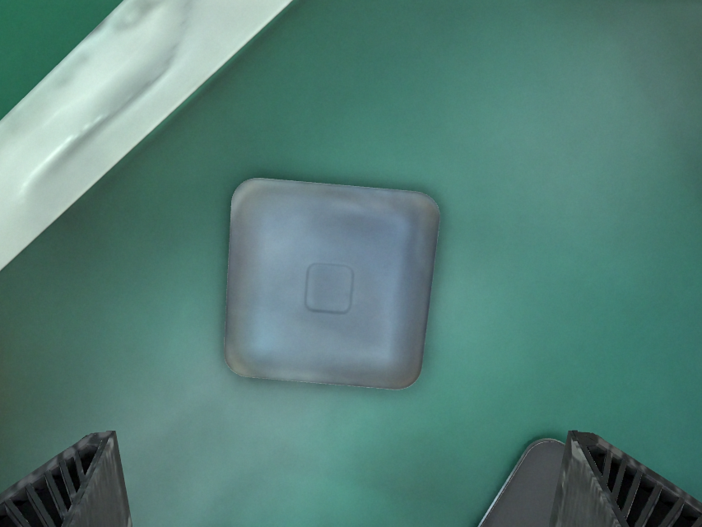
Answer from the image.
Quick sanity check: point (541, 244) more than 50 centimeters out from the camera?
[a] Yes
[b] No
b
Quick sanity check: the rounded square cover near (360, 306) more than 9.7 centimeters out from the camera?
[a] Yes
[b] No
a
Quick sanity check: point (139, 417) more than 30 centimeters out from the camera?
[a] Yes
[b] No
b
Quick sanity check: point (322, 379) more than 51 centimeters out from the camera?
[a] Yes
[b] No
b
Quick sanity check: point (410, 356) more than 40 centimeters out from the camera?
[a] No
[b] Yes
a
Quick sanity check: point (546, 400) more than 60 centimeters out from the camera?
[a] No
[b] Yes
a
